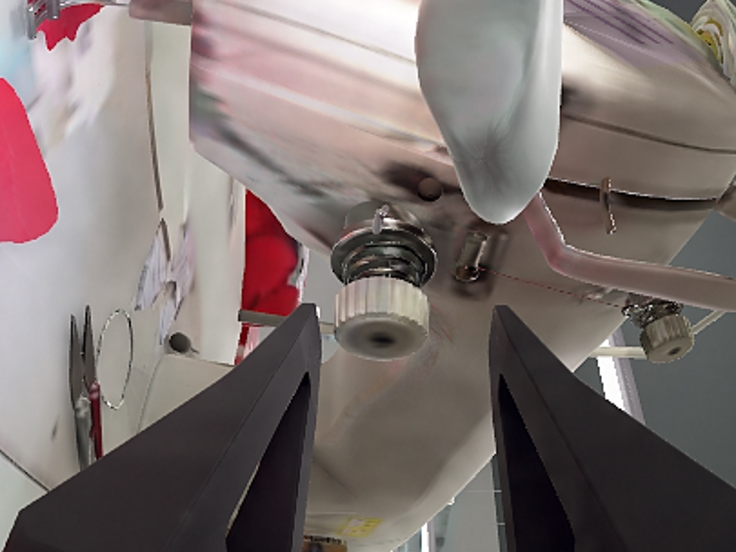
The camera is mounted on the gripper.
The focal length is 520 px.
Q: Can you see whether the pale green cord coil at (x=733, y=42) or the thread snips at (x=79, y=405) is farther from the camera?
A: The thread snips, I'd say.
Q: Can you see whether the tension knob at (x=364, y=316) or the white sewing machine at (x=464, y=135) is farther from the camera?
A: The tension knob, I'd say.
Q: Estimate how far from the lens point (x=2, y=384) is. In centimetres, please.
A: Around 14.5 centimetres.
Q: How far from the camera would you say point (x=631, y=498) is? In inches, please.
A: About 1.9 inches from the camera.
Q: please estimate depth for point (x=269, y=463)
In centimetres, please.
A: Around 9.7 centimetres.
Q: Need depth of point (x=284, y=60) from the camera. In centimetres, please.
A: The camera is 10.9 centimetres from point (x=284, y=60).
